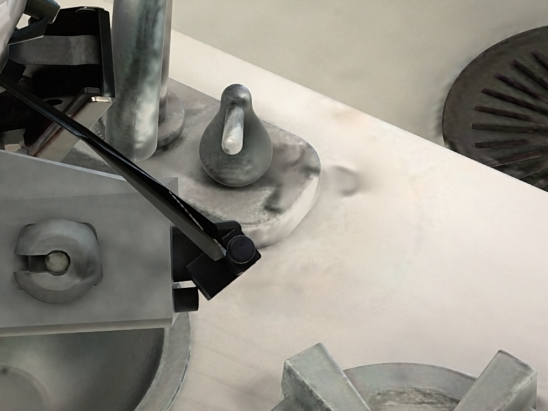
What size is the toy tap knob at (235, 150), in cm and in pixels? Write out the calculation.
Physical span ≈ 3.4 cm
Endpoints: (218, 110), (250, 183)
Apparent span = √((250 − 218)² + (183 − 110)²) = 80 px
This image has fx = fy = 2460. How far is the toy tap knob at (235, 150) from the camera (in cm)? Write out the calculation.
Distance from the camera = focal length × physical span / apparent span = 2460 × 3.4 / 80 = 104.5 cm
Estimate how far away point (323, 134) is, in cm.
105.2
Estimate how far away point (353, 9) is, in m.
1.762
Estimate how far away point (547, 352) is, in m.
0.969
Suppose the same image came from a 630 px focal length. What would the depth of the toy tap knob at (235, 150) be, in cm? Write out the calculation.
Distance from the camera = focal length × physical span / apparent span = 630 × 3.4 / 80 = 26.8 cm
